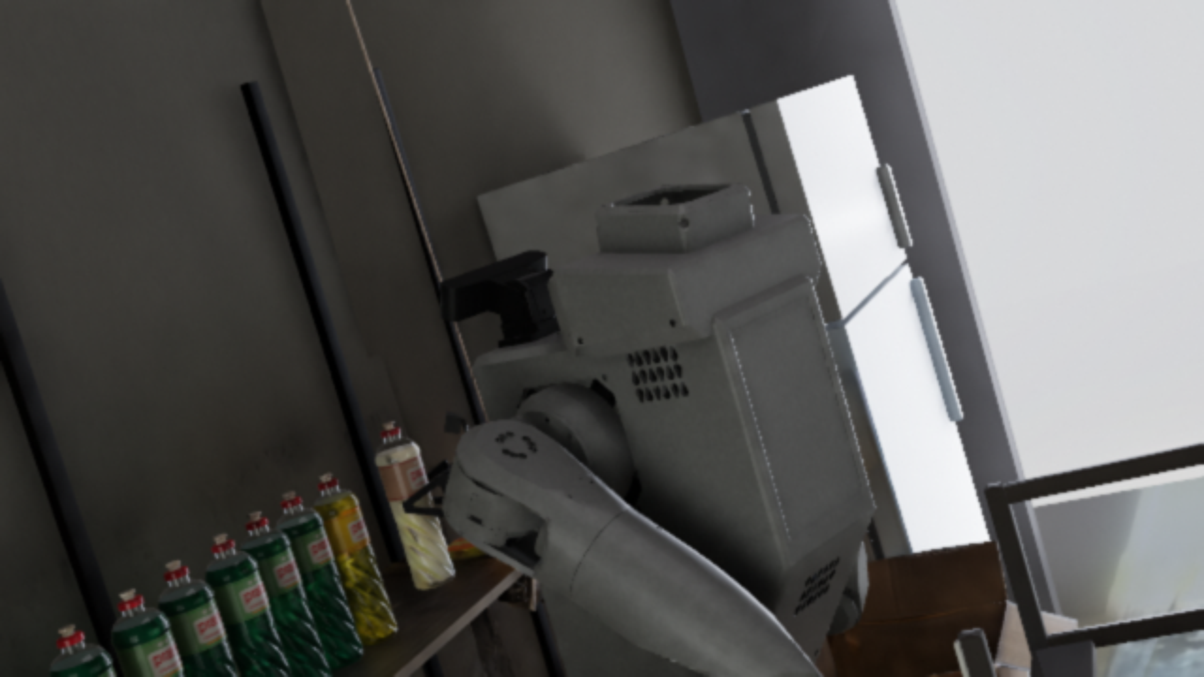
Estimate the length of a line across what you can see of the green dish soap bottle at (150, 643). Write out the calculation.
Real span ≈ 6.0 cm
Edge pixels: (117, 654), (172, 637)
Span in the image = √((172 - 117)² + (654 - 637)²) = 58 px
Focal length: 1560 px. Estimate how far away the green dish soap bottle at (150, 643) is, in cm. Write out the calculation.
Depth = focal length · real span / span in the image = 1560 · 6.0 / 58 = 161.4 cm
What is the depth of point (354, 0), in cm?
287.5
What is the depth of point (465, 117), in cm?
319.3
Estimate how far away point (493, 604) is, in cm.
288.4
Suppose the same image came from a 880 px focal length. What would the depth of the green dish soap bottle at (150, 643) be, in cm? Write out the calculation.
Depth = focal length · real span / span in the image = 880 · 6.0 / 58 = 91.0 cm
